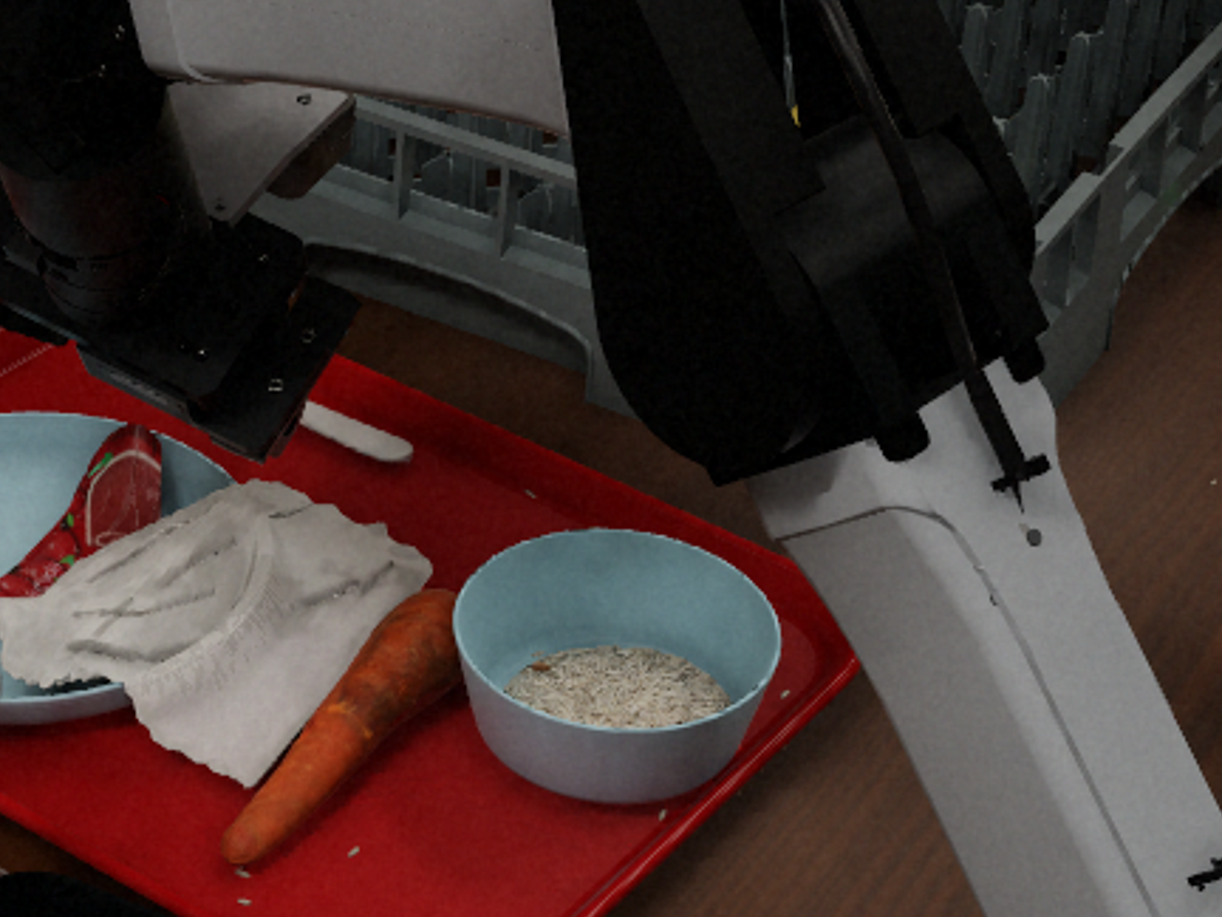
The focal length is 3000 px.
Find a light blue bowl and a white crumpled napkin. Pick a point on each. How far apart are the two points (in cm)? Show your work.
Light blue bowl: pixel (683, 578), depth ≈ 113.2 cm
White crumpled napkin: pixel (205, 680), depth ≈ 109.4 cm
Difference across the image ≈ 18.1 cm
Depth difference = 113.2 − 109.4 = 3.8 cm
Total distance = √(difference across the image² + depth difference²) = √(18.1² + 3.8²) = 18.5 cm
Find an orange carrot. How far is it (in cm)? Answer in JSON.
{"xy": [408, 652], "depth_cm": 109.4}
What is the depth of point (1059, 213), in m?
1.250
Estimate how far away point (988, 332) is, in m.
0.712
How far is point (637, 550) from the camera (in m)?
1.134
